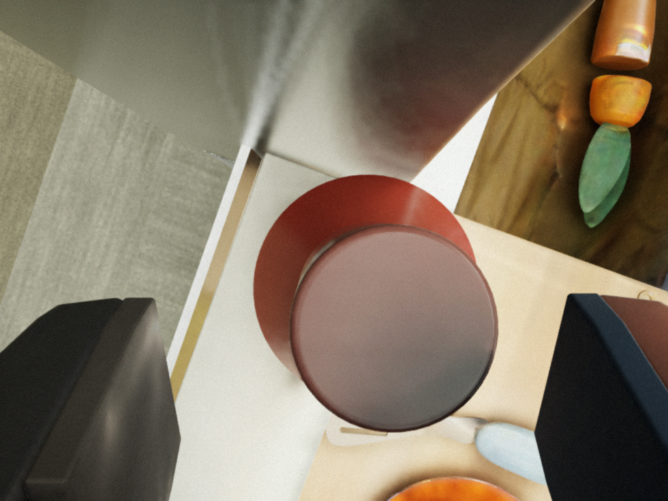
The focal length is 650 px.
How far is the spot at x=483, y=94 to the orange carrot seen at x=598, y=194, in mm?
390 mm
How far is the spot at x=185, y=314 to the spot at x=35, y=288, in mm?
768 mm
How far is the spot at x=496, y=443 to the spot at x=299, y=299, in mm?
262 mm
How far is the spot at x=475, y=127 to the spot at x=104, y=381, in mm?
265 mm
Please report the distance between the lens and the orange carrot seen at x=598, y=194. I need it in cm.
40.5 cm
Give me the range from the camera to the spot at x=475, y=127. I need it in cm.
30.2 cm
